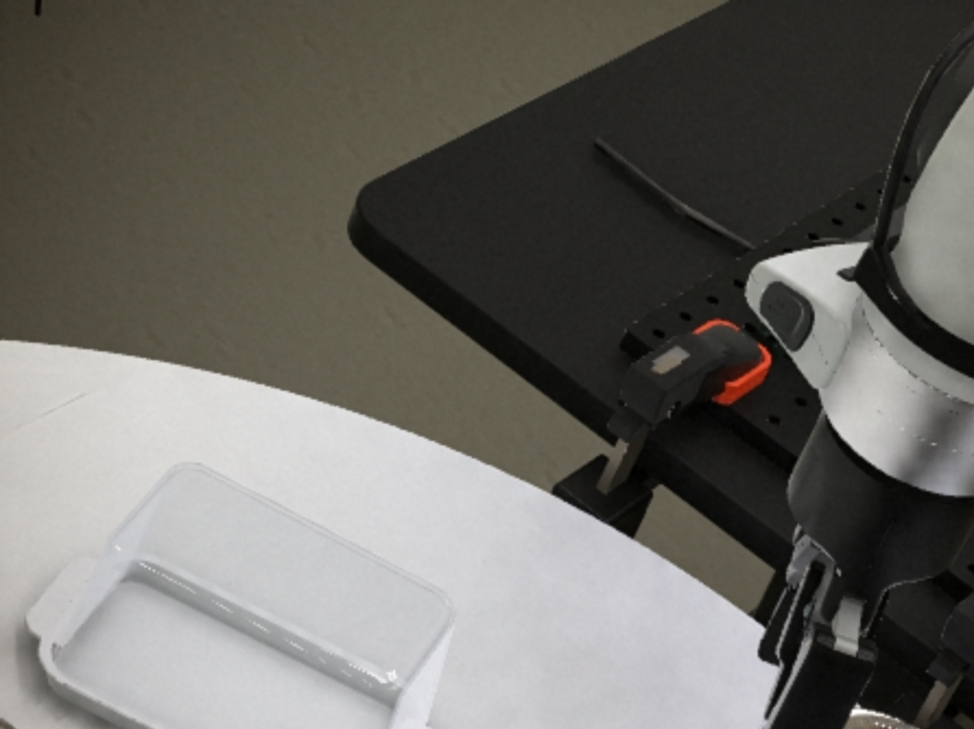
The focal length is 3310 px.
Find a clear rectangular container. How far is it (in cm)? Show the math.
Pixel: (184, 614)
Opposite edges: (98, 553), (425, 725)
Size in the image = √((425 - 98)² + (725 - 553)²) = 369 px
Real size ≈ 15.8 cm
Depth = focal length · real size / size in the image = 3310 · 15.8 / 369 = 141.7 cm
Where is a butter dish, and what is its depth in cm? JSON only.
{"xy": [73, 577], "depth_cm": 143.6}
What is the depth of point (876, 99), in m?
1.963
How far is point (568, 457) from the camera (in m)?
2.873
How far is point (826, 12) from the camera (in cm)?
201.9
